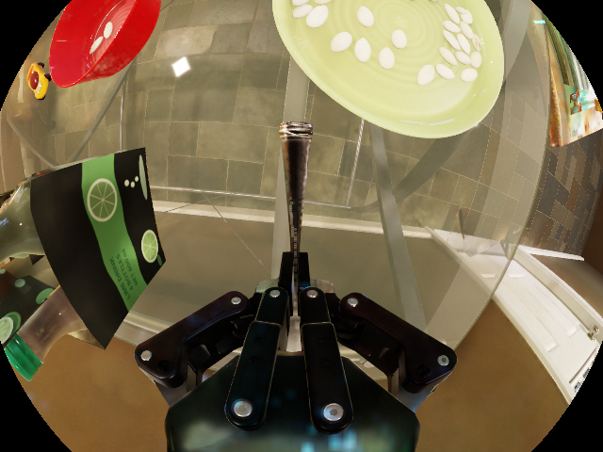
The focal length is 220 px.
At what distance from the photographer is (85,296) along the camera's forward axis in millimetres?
80

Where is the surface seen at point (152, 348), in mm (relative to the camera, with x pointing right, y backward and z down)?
(-58, -64, 48)

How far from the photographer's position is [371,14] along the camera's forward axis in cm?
10.0

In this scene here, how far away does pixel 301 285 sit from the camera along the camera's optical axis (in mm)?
109

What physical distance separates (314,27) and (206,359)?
20.4 cm

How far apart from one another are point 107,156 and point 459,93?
0.261m

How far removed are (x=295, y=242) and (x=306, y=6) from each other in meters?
0.165

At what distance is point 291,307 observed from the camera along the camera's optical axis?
0.114 m

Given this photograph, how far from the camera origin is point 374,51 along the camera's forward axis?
11.5 centimetres

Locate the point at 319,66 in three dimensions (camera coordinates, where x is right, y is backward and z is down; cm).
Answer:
(1.2, -12.2, -10.7)

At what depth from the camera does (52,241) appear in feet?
0.199

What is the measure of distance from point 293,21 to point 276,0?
21 mm

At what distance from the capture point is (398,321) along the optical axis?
0.081m

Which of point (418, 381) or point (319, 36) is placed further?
point (319, 36)

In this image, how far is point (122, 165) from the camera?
119 mm

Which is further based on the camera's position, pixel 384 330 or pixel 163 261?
pixel 163 261

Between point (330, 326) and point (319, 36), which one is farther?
point (319, 36)

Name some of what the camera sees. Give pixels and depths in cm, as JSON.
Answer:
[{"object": "pumpkin seed", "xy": [347, 40], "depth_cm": 11.0}, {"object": "green plate", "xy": [399, 110], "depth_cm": 13.3}, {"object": "red bowl", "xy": [124, 49], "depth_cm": 8.6}]
